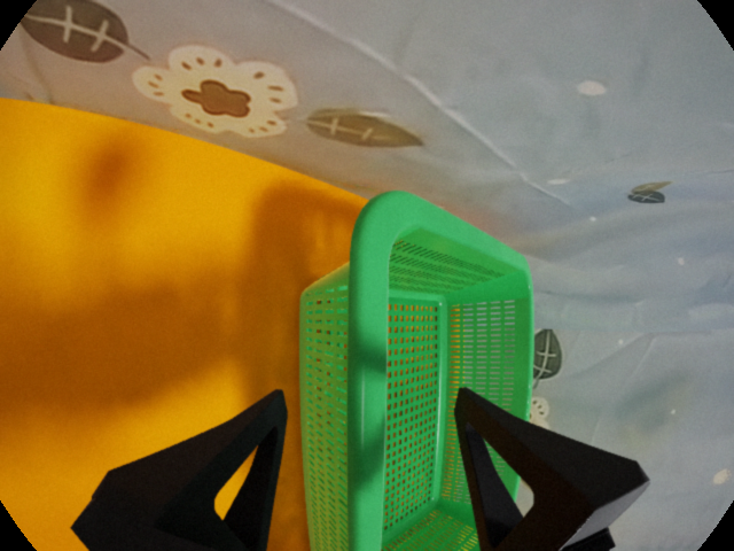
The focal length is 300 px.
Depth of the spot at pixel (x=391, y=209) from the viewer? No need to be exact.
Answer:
about 13 cm
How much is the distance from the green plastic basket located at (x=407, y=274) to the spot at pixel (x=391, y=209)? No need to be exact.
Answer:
about 11 cm
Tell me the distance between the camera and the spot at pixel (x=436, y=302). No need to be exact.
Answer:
about 33 cm
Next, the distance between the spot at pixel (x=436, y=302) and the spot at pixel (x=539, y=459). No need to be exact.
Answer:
about 28 cm
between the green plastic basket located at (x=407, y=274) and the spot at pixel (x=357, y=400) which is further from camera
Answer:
the green plastic basket located at (x=407, y=274)
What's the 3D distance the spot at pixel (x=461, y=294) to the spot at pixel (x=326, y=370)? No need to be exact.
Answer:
about 21 cm
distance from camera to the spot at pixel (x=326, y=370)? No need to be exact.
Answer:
about 16 cm
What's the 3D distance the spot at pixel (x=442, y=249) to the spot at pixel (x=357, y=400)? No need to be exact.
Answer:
about 11 cm
